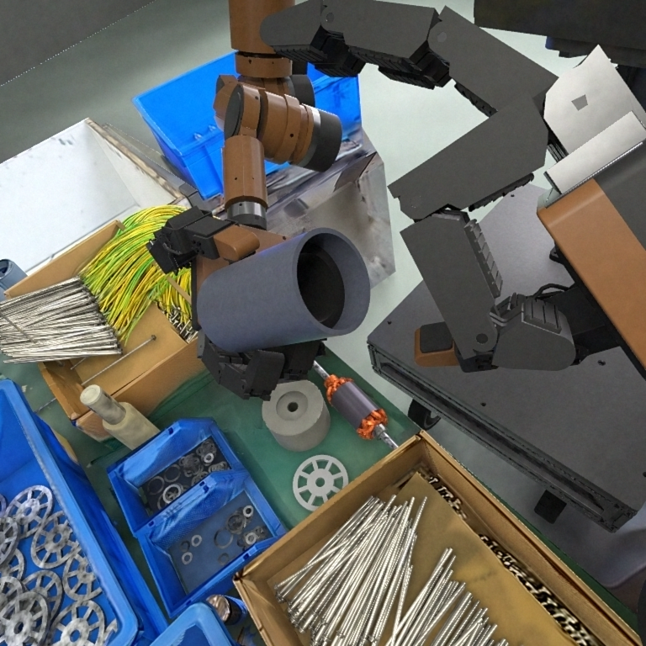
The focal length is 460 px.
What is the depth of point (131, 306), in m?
0.773
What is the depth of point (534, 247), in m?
1.025
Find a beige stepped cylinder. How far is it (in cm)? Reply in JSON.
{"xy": [119, 419], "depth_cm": 62.2}
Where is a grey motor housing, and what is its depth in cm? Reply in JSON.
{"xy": [270, 310], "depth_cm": 30.5}
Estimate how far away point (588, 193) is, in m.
0.128
